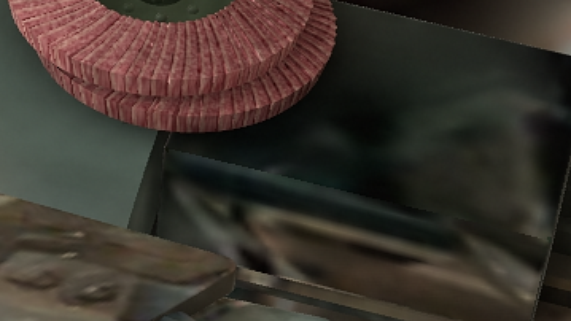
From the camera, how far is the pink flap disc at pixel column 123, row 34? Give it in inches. 29.8in.
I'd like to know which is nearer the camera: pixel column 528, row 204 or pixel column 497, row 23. Pixel column 528, row 204.
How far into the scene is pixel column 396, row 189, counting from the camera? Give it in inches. 29.6in.
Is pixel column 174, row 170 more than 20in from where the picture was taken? Yes.
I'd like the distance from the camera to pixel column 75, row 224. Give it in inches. 27.3in.
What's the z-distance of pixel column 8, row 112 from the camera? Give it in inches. 30.1in.
